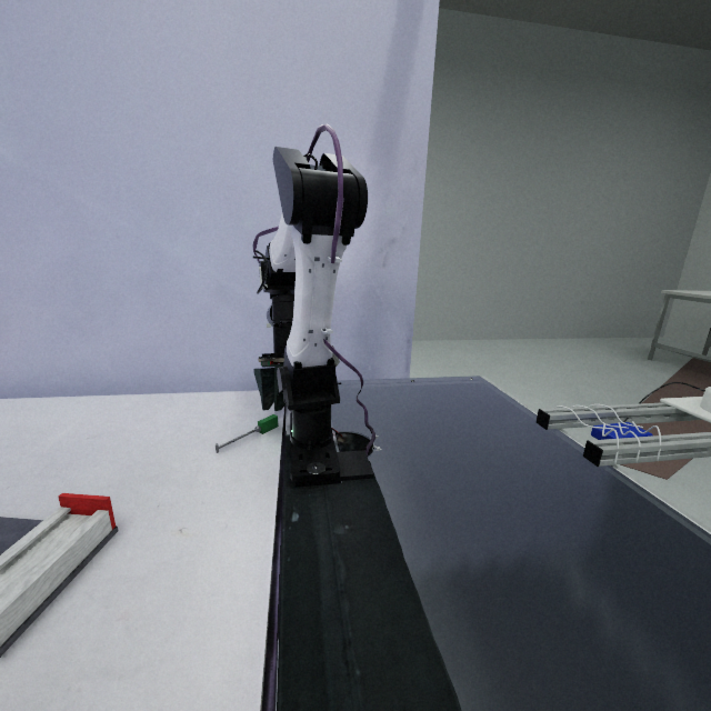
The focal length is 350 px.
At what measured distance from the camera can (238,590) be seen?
1.127 ft

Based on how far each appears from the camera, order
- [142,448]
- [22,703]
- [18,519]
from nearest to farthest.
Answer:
[22,703] → [18,519] → [142,448]

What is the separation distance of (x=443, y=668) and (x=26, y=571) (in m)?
0.379

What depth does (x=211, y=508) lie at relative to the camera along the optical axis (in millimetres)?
449

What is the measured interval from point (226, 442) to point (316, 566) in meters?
0.277

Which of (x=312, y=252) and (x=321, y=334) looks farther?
(x=321, y=334)

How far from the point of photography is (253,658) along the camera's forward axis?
28.7 cm

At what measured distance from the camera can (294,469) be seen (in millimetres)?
501

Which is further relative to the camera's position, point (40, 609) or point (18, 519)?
point (18, 519)

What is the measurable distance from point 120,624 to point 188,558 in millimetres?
75

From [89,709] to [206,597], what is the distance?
99 mm

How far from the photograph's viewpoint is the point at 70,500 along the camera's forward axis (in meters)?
0.392

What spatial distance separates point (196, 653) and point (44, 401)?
689 millimetres

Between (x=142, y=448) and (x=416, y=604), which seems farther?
(x=142, y=448)

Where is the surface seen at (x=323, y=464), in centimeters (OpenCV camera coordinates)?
(-4.5, 15.7, 50.9)

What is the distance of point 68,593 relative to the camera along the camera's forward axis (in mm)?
335

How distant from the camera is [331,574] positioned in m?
0.362

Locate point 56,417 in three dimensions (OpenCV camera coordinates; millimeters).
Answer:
(-563, 116, 667)

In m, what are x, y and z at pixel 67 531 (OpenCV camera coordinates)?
(-0.303, 0.185, 0.373)

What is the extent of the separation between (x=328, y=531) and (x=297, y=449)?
158 mm

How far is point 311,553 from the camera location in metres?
0.389

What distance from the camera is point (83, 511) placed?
39.5 centimetres

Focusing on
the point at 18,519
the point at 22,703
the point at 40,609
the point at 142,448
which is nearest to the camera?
the point at 22,703
